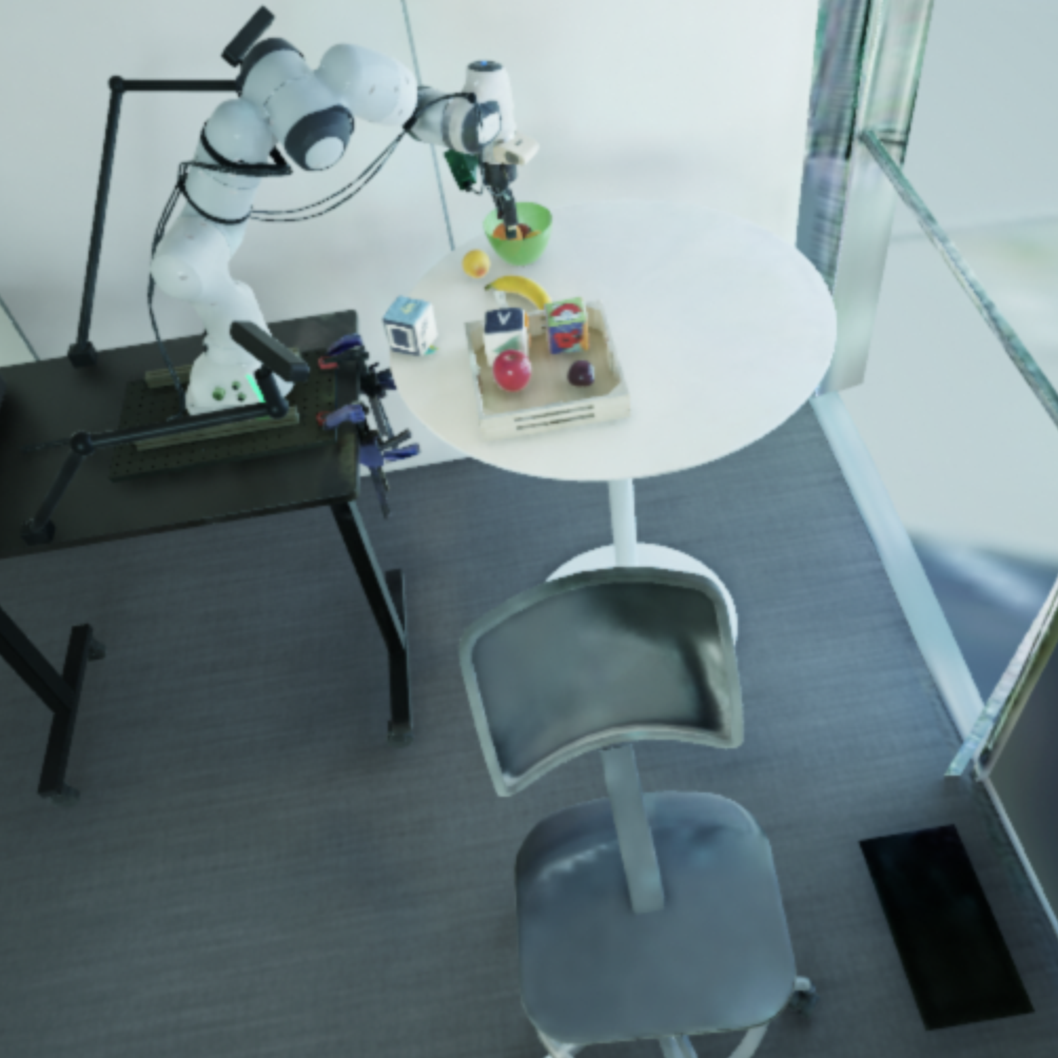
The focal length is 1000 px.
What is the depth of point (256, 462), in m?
1.995
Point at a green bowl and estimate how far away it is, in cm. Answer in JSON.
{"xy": [508, 253], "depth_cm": 216.4}
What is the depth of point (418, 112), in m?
1.897
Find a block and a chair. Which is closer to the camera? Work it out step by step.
Block: at (407, 312), depth ≈ 200.7 cm
Chair: at (633, 867), depth ≈ 179.0 cm
Depths: 179.0 < 200.7
Closer: chair
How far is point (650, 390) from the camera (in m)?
1.923
